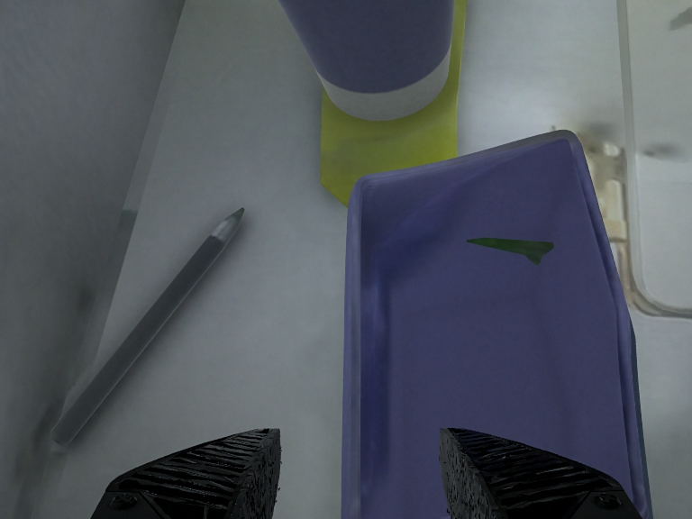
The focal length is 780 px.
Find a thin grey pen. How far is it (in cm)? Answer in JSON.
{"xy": [60, 432], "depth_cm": 31.7}
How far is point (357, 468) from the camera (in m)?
0.204
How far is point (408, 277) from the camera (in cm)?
30.5
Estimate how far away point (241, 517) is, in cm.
14.0
